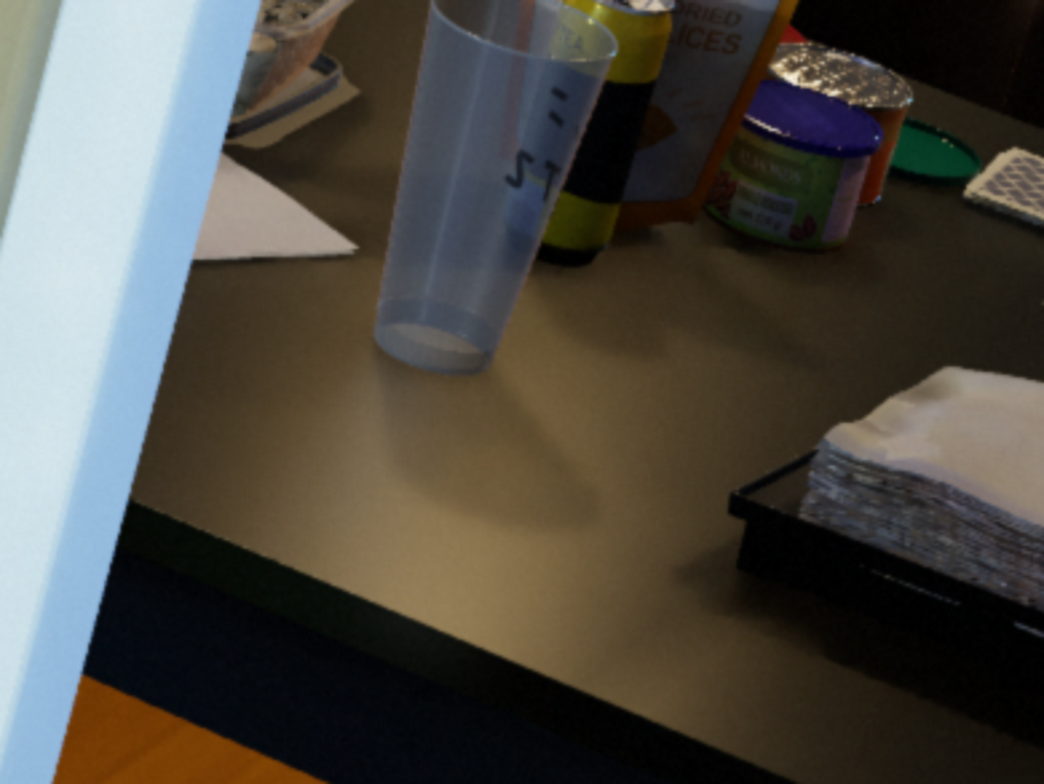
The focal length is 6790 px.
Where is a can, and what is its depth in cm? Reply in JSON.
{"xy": [772, 193], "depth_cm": 356.6}
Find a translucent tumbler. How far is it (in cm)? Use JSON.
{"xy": [483, 231], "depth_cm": 326.0}
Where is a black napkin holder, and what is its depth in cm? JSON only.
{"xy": [766, 509], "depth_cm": 313.5}
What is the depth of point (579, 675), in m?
3.007
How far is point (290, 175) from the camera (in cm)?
350.3
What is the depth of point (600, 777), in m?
3.032
